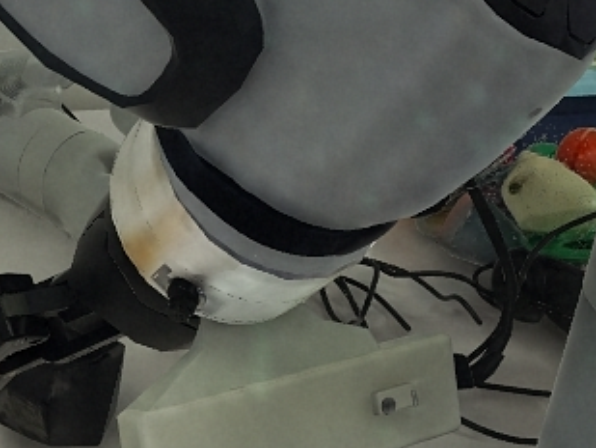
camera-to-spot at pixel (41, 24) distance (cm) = 29
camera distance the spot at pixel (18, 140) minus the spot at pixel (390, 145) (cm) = 49
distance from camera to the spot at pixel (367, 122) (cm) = 27
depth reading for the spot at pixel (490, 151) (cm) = 28
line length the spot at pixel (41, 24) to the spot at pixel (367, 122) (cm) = 9
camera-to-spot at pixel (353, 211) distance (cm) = 30
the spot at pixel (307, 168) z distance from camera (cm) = 29
